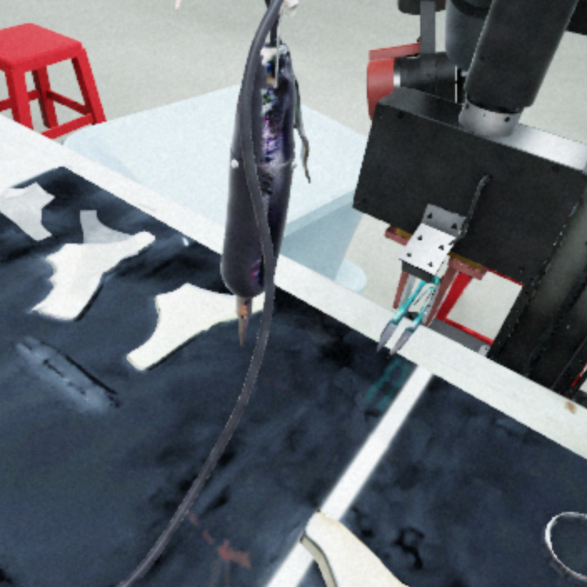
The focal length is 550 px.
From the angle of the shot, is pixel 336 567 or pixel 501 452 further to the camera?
pixel 501 452

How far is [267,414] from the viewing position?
444mm

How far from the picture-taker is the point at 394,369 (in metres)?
0.497

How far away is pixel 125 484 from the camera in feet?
1.263

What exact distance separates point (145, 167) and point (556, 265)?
2.333ft

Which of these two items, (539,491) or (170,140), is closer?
(539,491)

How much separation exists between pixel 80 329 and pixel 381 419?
27.2 cm

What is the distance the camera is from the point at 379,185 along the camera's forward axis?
1.339ft

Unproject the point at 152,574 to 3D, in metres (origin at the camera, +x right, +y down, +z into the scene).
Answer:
(-0.089, 0.176, 0.346)

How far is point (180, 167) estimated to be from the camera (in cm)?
98.2

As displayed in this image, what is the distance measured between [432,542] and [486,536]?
39 mm

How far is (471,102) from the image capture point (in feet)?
1.153

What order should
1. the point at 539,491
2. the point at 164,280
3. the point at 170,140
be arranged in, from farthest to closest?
the point at 170,140 > the point at 164,280 > the point at 539,491

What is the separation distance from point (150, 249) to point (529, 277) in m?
0.367

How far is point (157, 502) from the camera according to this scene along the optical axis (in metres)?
0.379

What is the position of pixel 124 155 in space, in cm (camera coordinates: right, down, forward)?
(-31.4, -25.5, 98.1)

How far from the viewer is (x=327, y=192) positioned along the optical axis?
3.147 feet

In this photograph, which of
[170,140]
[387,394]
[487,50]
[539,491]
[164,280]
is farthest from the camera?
[170,140]

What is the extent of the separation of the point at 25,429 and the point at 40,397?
1.15 inches

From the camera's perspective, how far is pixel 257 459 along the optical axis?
0.414 m

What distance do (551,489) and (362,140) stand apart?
2.696 feet

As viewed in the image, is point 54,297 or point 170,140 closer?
point 54,297

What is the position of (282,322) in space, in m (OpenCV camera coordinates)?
(-0.011, 0.027, 0.521)
